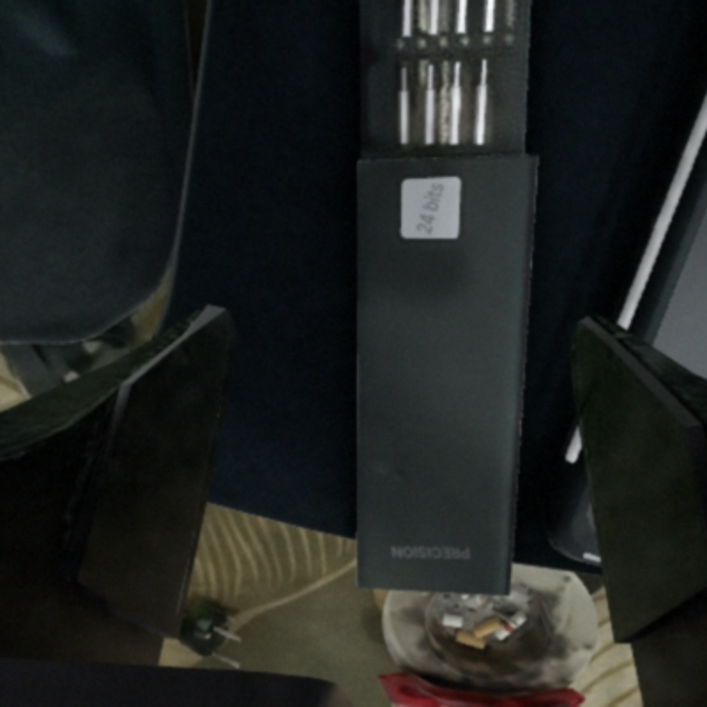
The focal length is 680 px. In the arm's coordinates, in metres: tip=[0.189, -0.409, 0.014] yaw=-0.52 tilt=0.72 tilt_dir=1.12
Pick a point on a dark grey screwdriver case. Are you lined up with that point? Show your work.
Dark grey screwdriver case: pixel (456, 227)
Going straight down, the gripper lands at: (413, 244)
Gap right in the picture ≈ 0.014 m
Gap up in the picture ≈ 0.006 m
Picture right, in the arm's axes = (cos(yaw), sin(yaw)) = (cos(-0.52), sin(-0.52)) = (0.868, -0.497)
Picture up, in the arm's axes = (-sin(yaw), cos(yaw)) = (0.497, 0.868)
Move = gap right · picture right + gap up · picture up = 0.014 · (0.868, -0.497) + 0.006 · (0.497, 0.868) = (0.015, -0.002) m
Goal = tip + move = (0.189, -0.409) + (0.015, -0.002) = (0.204, -0.411) m
Distance to move = √(0.015² + (-0.002)²) = 0.015 m
Lined up (within 0.02 m)? 0.015 < 0.02, so yes
